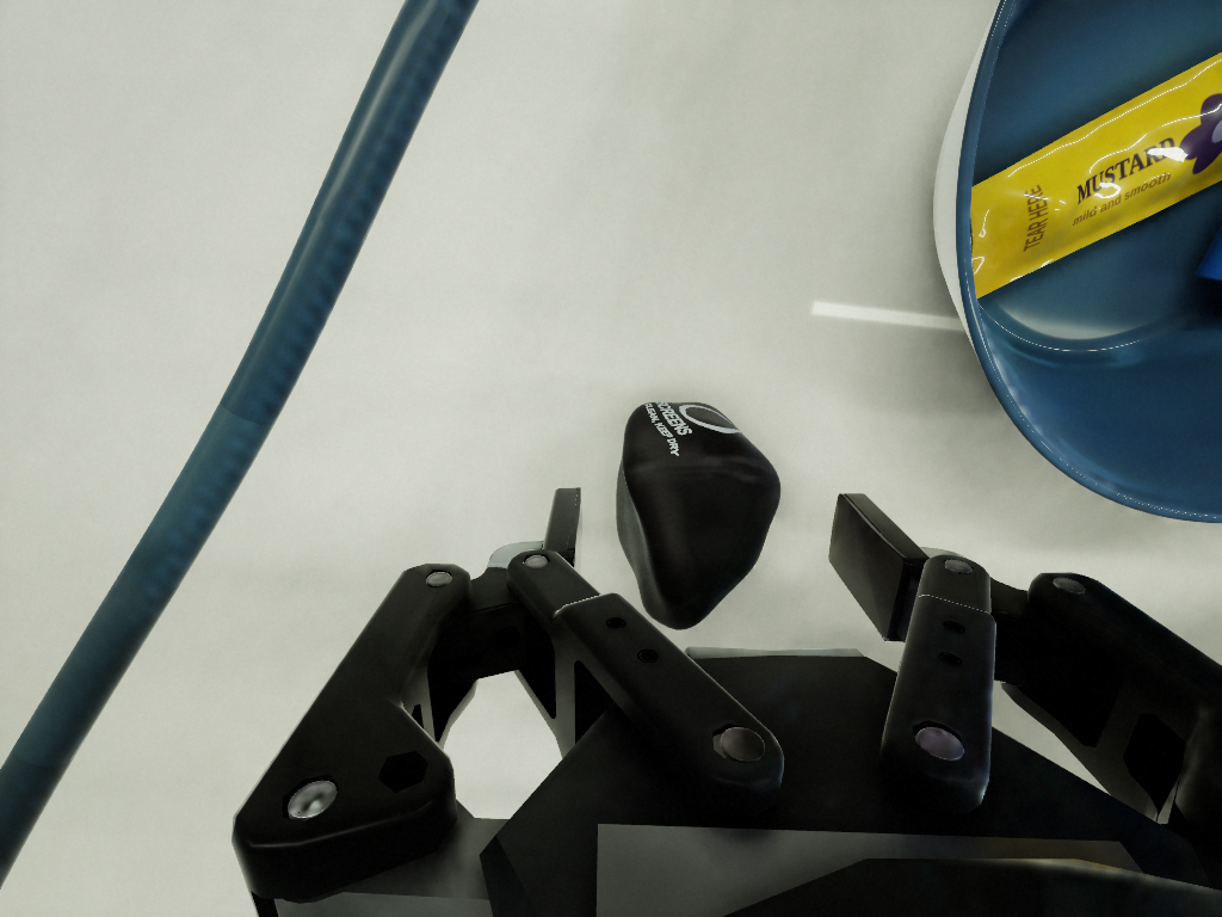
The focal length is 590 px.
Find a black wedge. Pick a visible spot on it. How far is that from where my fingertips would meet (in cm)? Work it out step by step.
Where the fingertips would meet: pixel (704, 507), depth ≈ 17.3 cm
Black wedge: pixel (693, 546), depth ≈ 16.7 cm
Ahead = object depth - fingertip depth = 16.7 - 17.3 = -0.6 cm
Right of the fingertips ≈ -0.4 cm
Down from the fingertips ≈ 1.0 cm
Straight-line distance = √(ahead² + right² + down²) = √((-0.6)² + (-0.4)² + 1.0²) = 1.2 cm
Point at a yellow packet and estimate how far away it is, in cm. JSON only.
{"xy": [1141, 174], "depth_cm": 16.8}
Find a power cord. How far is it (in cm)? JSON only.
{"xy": [389, 104], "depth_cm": 9.3}
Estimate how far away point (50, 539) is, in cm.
21.9
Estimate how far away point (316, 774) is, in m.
0.07
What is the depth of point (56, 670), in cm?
23.9
